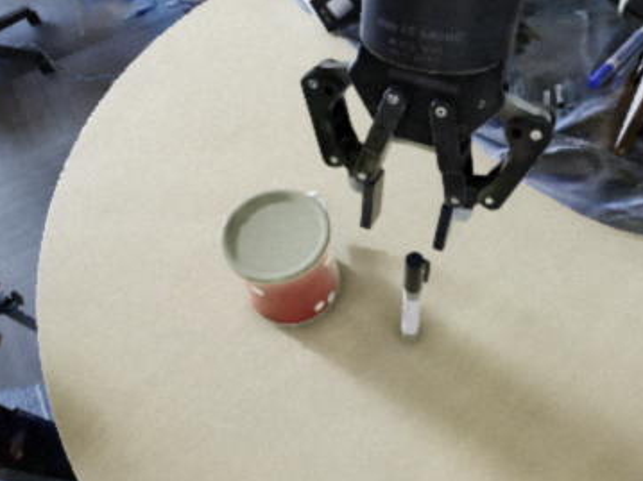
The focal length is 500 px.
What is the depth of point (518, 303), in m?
0.476
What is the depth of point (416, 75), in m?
0.256
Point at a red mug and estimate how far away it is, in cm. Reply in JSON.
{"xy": [282, 283], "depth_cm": 40.4}
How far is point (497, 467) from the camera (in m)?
0.400
